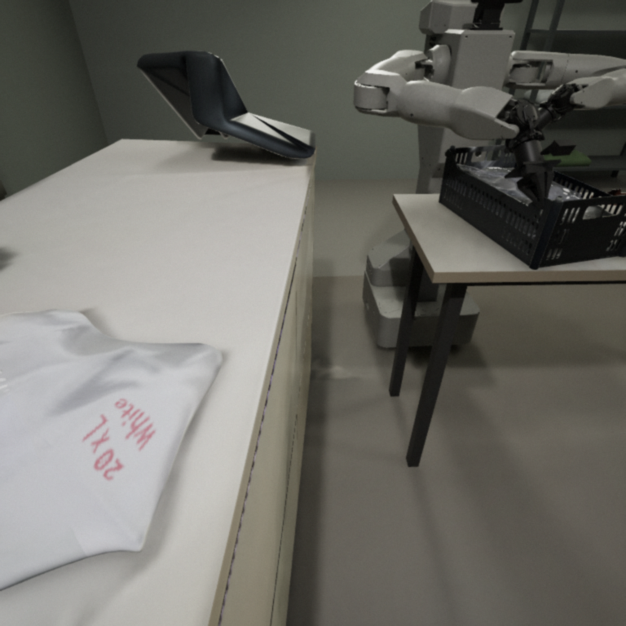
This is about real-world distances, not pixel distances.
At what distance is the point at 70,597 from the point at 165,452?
119 millimetres

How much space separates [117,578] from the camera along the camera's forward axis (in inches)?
11.92

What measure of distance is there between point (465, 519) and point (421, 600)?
0.316 meters

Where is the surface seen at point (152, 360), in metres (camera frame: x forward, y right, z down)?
(0.459, -0.182, 0.054)

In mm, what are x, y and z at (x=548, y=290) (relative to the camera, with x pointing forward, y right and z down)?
(2590, 1506, -143)

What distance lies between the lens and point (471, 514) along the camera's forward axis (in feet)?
4.647

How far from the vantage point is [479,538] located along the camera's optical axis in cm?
135.2

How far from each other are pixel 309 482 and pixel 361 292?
1.337 m

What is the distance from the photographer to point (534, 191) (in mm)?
966

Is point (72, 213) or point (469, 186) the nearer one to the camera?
point (72, 213)

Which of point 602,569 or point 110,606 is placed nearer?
point 110,606

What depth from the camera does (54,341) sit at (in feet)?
1.562

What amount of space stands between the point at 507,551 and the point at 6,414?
4.851 ft

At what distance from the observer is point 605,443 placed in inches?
65.19

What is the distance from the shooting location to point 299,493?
147.6cm

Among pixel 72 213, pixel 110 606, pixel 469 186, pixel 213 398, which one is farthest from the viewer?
pixel 469 186

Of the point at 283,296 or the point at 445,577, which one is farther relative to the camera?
the point at 445,577

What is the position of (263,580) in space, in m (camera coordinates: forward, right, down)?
(0.606, -0.074, 0.400)

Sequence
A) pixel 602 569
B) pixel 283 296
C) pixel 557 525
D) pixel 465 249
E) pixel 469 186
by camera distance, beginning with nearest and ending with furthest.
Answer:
1. pixel 283 296
2. pixel 465 249
3. pixel 469 186
4. pixel 602 569
5. pixel 557 525

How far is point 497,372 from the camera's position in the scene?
6.512 feet

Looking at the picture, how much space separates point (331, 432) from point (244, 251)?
115.1cm

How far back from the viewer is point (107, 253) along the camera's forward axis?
0.724 metres

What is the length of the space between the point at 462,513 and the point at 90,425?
55.41 inches
